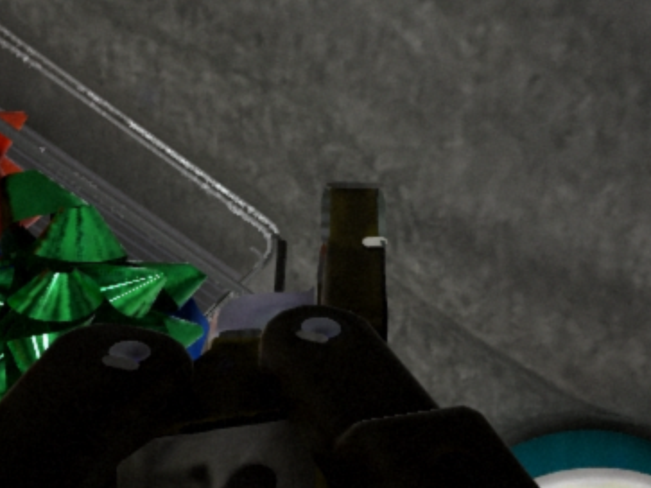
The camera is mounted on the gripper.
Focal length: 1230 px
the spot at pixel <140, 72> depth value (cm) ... 29.6
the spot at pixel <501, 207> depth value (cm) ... 31.4
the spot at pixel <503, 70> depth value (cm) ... 29.4
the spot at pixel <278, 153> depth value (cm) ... 30.6
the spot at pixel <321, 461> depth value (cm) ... 10.7
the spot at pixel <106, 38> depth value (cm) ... 29.0
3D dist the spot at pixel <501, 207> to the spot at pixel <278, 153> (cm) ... 5.9
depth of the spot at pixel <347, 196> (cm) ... 15.8
